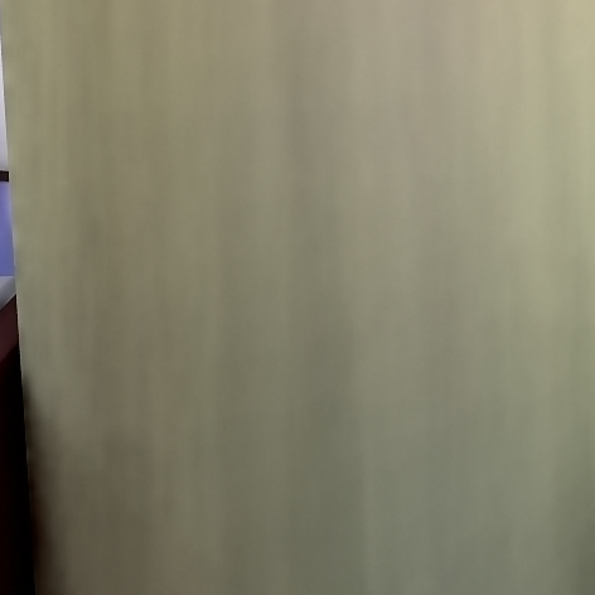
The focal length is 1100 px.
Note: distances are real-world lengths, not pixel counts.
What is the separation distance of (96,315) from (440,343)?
0.016 meters

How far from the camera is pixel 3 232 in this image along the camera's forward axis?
0.463 meters

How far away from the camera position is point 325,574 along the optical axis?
45mm

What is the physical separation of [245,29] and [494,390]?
19 millimetres

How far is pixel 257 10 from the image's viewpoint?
0.154 ft

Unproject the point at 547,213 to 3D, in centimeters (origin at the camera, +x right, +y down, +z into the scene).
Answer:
(1.1, -0.4, 4.8)

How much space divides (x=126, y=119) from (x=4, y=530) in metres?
0.022

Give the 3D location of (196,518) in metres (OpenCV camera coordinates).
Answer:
(-0.004, 0.009, 0.047)

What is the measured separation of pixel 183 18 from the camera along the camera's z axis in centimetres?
4.8

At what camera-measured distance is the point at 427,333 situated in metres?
0.046

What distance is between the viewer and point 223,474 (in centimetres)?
4.7

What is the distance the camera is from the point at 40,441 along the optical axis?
5.5 centimetres

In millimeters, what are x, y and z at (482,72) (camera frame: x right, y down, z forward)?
(8, -10, 47)

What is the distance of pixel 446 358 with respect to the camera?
46mm

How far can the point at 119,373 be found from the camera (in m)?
0.049

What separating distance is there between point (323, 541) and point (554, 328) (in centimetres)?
1.4
